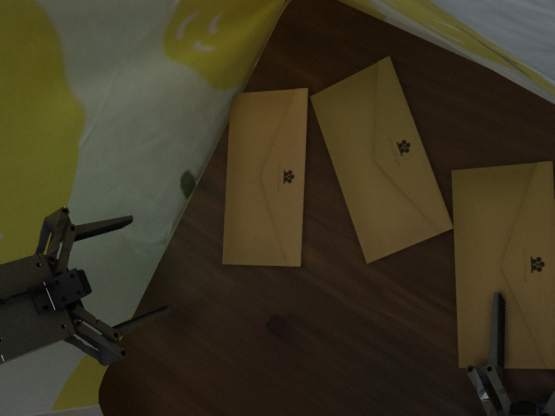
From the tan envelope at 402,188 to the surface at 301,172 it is 5.1 inches.
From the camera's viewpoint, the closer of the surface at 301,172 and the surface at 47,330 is the surface at 47,330.
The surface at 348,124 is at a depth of 41.9 inches.
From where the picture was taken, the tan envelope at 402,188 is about 40.2 inches away.
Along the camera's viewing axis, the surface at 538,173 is 37.6 inches out.
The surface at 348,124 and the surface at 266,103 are 4.5 inches apart.
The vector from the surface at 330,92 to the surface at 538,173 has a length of 10.3 inches.
